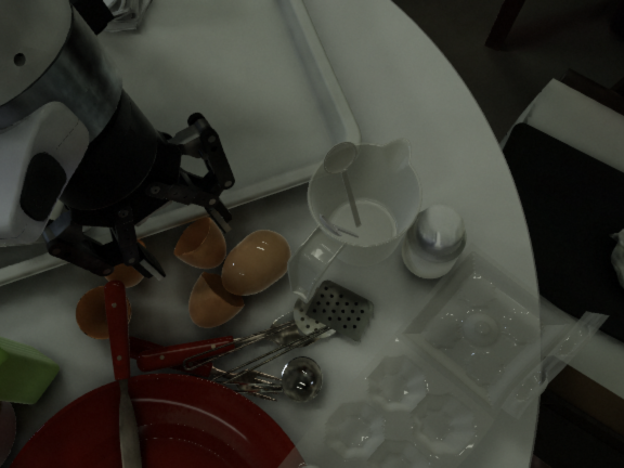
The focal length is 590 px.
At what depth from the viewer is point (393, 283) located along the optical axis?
0.502 m

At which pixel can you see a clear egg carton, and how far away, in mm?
(465, 362), 463 mm

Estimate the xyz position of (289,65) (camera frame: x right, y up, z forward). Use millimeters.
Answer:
(-22, 164, 575)

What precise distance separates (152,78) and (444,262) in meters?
0.338

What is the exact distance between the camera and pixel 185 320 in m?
0.501

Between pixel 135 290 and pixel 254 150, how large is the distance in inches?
6.53

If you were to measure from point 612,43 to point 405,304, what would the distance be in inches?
48.24

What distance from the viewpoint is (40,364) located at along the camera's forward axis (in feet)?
1.507

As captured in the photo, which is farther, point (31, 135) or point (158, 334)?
point (158, 334)

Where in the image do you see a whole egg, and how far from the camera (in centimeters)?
[251,252], 47.1 centimeters

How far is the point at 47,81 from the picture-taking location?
270 millimetres

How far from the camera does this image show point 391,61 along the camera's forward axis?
1.890ft

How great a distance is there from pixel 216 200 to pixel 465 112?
0.847ft

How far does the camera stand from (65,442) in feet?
1.498

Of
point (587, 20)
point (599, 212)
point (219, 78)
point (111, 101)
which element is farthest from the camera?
point (587, 20)

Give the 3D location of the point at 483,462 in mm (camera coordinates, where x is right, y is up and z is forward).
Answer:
(130, -172, 451)

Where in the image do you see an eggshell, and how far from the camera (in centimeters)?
(212, 300), 46.1 centimeters

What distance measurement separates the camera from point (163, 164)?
38.4cm

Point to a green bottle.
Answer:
(2, 372)

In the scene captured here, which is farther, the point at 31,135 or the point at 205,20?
the point at 205,20

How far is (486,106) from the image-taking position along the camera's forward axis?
1379 millimetres
